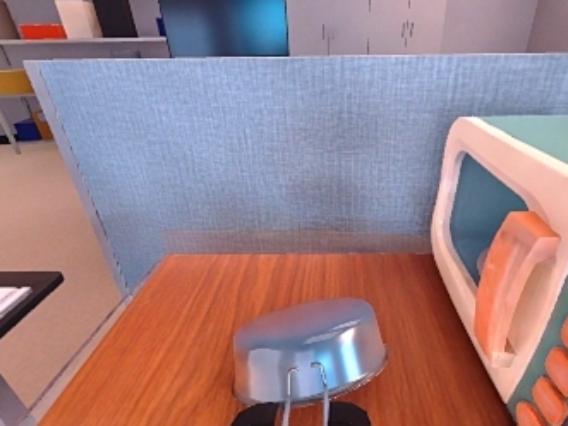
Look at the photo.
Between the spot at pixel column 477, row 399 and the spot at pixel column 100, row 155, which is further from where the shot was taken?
spot at pixel column 100, row 155

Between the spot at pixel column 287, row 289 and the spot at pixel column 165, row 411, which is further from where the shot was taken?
spot at pixel column 287, row 289

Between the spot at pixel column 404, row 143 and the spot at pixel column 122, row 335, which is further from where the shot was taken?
spot at pixel column 404, row 143

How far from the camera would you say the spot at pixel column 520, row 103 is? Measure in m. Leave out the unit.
0.258

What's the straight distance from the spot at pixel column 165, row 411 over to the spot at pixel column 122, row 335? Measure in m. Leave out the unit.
0.083

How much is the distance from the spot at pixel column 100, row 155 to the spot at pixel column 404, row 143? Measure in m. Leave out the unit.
0.449

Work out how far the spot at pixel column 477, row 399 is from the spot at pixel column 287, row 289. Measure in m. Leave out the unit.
0.166

